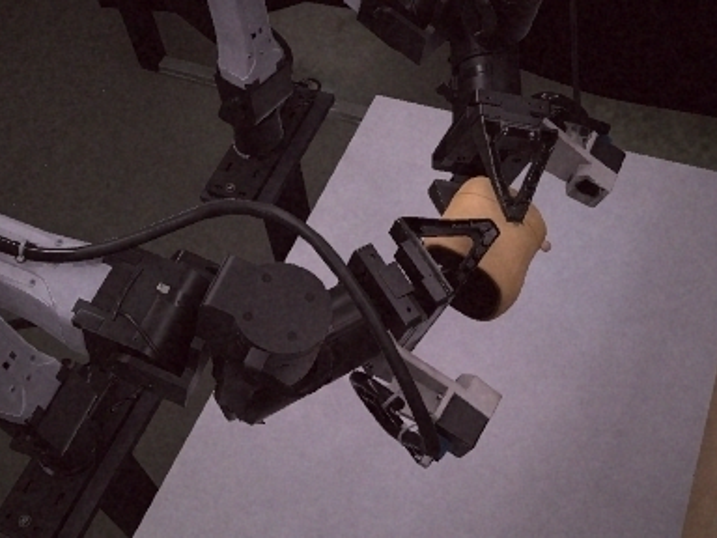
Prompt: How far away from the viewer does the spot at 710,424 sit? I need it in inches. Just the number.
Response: 36.4

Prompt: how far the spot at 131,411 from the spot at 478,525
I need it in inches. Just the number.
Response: 15.4

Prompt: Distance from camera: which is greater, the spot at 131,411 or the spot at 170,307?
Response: spot at 131,411

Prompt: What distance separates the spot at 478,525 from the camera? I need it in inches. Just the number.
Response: 34.0

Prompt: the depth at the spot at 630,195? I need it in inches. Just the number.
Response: 42.5

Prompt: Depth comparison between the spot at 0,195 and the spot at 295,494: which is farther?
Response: spot at 0,195

